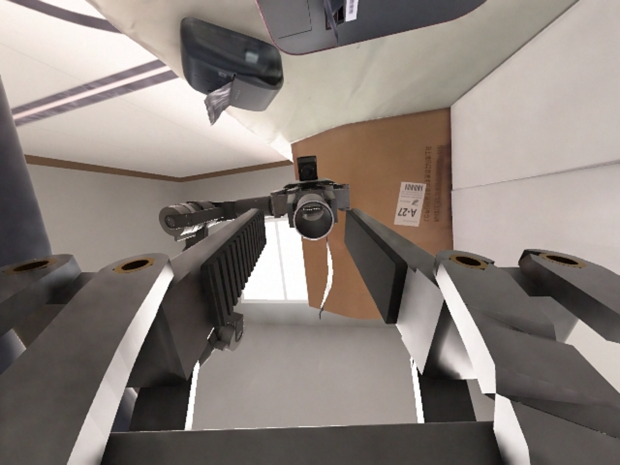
the grey portable printer located at x=231, y=68 vs the black hollow cylinder located at x=318, y=229 nearer: black hollow cylinder
3D dist the black hollow cylinder located at x=318, y=229 to the grey portable printer located at x=231, y=68 (cm): 25.1
more distant of the dark paper strip located at x=333, y=8 / the point at x=504, y=220: point at x=504, y=220
z offset the point at x=537, y=157 from the point at x=618, y=167 (cm): 8.1
the point at x=192, y=27 distance from lens (cm): 21.2
